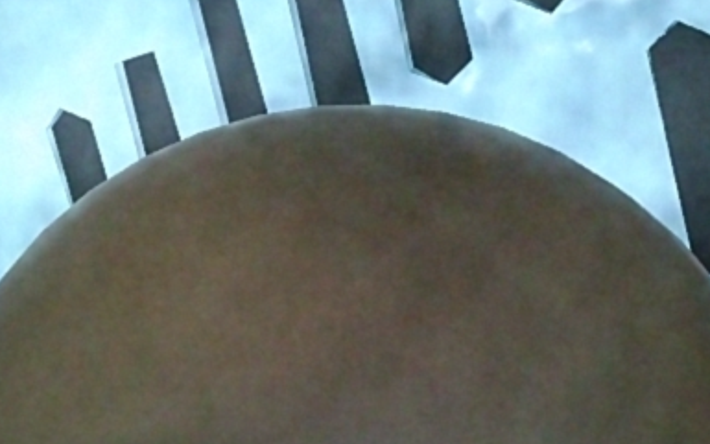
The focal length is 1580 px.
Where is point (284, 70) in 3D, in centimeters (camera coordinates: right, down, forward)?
(-1.0, -2.1, 22.4)

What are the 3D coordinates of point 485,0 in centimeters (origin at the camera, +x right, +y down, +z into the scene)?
(1.7, -2.8, 20.4)

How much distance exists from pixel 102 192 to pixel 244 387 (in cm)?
2.7

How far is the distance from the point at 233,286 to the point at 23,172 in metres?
0.16

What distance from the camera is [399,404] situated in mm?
100

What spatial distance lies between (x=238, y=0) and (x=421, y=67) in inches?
1.12

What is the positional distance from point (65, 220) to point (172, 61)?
115 millimetres

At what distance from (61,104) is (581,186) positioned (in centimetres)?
14.5

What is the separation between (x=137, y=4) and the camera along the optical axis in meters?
0.23

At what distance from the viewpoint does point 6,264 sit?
265 millimetres

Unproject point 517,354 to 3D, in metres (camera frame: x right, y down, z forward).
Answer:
(0.011, 0.009, 0.103)

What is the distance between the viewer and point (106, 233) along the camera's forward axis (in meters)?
0.12

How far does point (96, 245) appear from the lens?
0.11m

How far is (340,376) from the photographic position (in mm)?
102

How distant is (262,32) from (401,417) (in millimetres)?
131

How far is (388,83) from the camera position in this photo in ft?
0.71

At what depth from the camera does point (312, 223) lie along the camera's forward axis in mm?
110

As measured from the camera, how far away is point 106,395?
10.4cm
